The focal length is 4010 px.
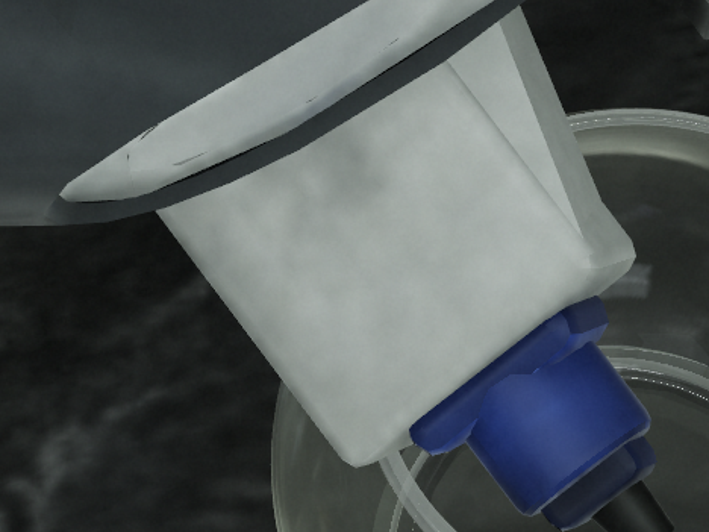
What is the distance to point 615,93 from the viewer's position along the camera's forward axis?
78.4 cm

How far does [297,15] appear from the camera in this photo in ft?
1.086

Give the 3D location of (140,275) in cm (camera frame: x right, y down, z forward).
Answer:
(-4.1, 0.2, 76.8)

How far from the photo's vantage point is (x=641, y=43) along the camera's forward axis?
788 mm

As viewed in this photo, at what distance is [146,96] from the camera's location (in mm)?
333

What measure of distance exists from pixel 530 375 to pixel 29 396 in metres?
0.316

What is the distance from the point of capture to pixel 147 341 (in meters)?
0.762

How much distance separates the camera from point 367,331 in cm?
45.5

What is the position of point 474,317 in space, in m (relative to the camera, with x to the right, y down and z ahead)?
(0.014, 0.006, 0.451)

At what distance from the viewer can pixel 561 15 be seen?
79.1 cm

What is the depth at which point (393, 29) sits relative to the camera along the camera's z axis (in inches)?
14.35

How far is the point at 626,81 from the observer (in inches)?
30.90

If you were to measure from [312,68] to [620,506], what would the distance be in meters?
0.112

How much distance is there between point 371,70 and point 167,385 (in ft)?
1.269

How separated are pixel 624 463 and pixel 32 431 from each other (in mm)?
314

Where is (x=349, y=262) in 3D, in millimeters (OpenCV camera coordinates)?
(-1, 0, 455)
